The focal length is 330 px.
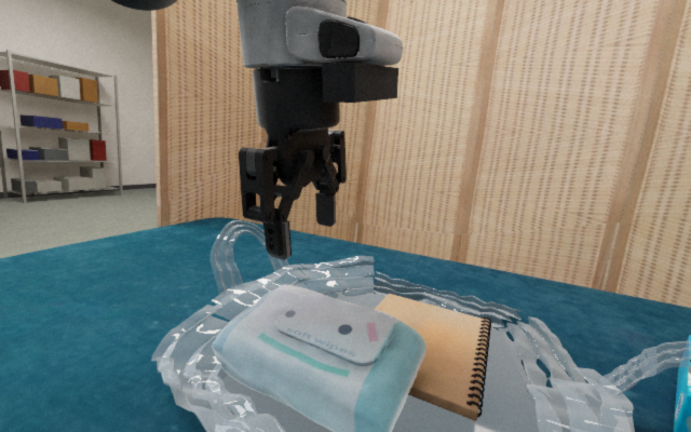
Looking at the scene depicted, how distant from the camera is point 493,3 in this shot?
3.872ft

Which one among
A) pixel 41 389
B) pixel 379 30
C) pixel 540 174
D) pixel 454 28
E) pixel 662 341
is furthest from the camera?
pixel 454 28

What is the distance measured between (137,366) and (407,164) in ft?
4.09

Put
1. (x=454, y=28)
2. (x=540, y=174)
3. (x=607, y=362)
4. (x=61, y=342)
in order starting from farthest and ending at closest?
(x=454, y=28)
(x=540, y=174)
(x=607, y=362)
(x=61, y=342)

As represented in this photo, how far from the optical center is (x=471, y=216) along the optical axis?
130.0cm

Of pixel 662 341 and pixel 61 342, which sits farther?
pixel 662 341

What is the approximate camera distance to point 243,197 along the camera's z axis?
26.7cm

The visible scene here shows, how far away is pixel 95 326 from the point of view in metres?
0.38

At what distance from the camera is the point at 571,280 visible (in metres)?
1.06

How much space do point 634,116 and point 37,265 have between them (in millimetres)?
1414

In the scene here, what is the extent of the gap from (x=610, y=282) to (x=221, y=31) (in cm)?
135.9

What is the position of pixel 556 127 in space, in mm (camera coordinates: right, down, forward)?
(685, -285, 1067)

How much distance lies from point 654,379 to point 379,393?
0.35 metres

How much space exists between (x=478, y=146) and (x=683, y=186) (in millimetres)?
579

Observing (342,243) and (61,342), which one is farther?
(342,243)

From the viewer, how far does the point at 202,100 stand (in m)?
0.93

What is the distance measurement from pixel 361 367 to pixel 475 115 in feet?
3.99

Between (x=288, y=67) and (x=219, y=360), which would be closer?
(x=288, y=67)

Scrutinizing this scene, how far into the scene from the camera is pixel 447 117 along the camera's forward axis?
131.2cm

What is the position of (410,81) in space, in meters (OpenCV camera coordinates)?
(0.272, -0.559, 1.369)

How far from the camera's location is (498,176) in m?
1.22

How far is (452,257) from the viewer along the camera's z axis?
136.6cm

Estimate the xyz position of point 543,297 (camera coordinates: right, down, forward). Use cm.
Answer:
(35.0, 14.4, 58.2)
